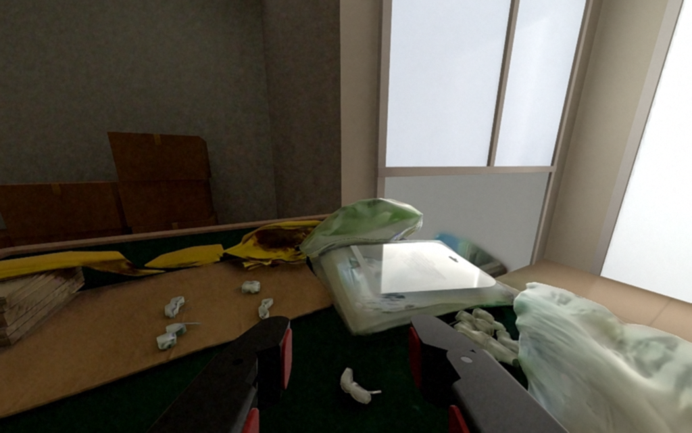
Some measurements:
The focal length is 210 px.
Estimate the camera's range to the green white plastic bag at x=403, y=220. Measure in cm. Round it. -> ~55 centimetres
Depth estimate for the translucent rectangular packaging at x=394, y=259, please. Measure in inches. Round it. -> ~15 inches
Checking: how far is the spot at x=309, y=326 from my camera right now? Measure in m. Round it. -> ~0.28 metres
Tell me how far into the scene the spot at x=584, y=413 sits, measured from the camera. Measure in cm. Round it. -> ~14 centimetres
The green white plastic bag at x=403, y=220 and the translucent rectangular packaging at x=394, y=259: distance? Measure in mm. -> ~199 millimetres
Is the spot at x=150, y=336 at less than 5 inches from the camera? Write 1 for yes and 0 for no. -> 0
